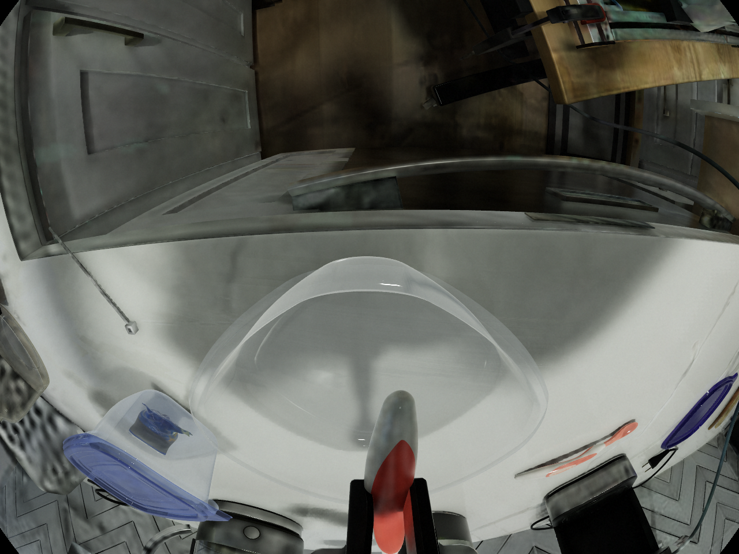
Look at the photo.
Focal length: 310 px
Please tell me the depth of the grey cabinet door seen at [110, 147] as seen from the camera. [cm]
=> approx. 27.0 centimeters
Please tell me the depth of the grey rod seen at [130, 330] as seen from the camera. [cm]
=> approx. 16.2 centimeters
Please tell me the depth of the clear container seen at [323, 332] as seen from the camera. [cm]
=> approx. 16.2 centimeters
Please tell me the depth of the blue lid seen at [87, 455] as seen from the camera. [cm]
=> approx. 13.6 centimeters
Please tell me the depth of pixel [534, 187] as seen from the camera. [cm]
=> approx. 32.2 centimeters
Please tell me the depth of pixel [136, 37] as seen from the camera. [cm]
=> approx. 23.3 centimeters
